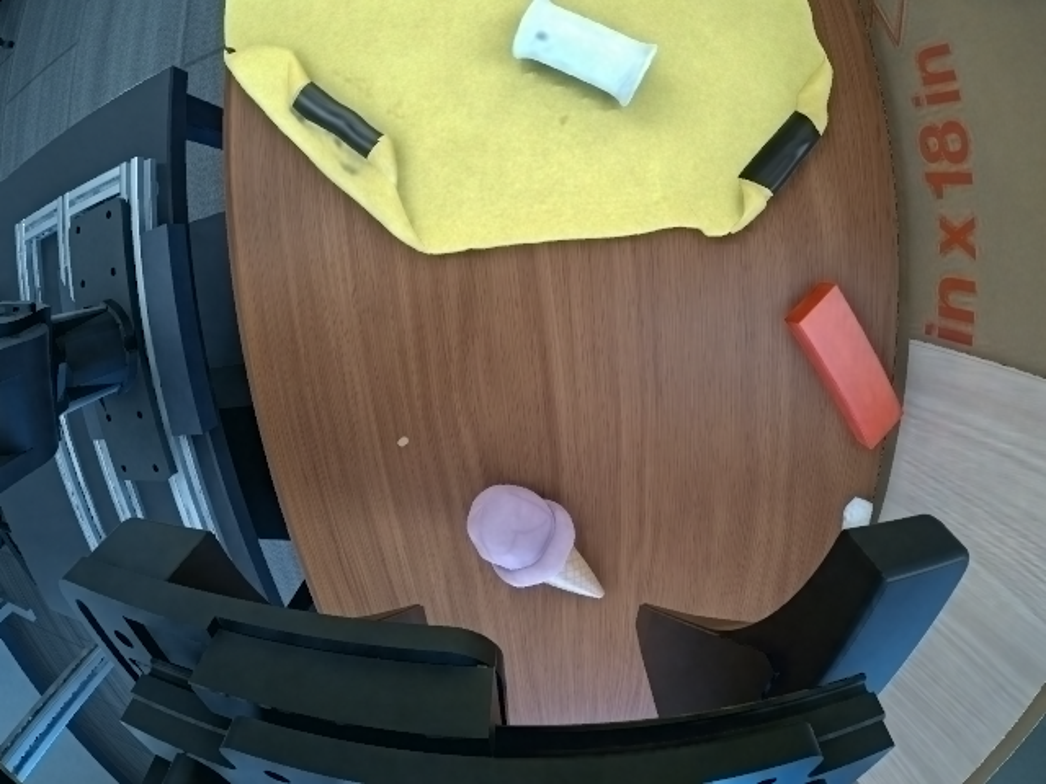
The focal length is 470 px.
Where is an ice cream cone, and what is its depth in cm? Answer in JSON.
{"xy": [541, 530], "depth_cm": 18.3}
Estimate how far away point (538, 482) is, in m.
0.215
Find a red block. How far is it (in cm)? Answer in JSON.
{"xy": [863, 402], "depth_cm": 18.8}
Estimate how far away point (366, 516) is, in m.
0.222
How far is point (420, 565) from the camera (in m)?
0.230
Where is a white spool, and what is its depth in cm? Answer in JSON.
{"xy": [556, 36], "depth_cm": 13.7}
